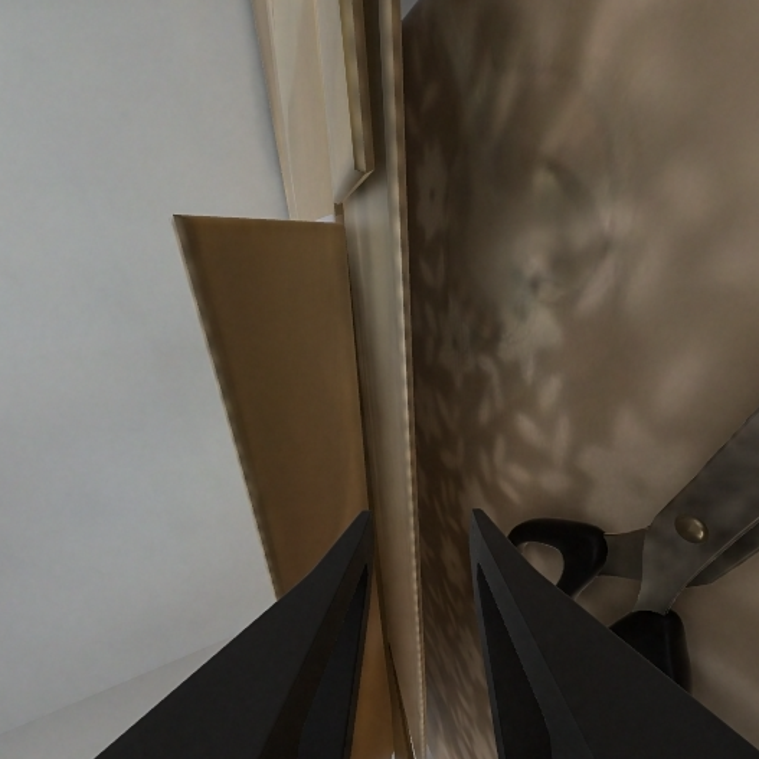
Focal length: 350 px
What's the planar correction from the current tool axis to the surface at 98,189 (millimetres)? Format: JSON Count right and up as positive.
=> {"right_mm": -294, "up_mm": 110}
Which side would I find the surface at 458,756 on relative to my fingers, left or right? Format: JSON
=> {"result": "right"}
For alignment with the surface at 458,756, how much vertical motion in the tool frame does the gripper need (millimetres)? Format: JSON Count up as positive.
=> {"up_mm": -311}
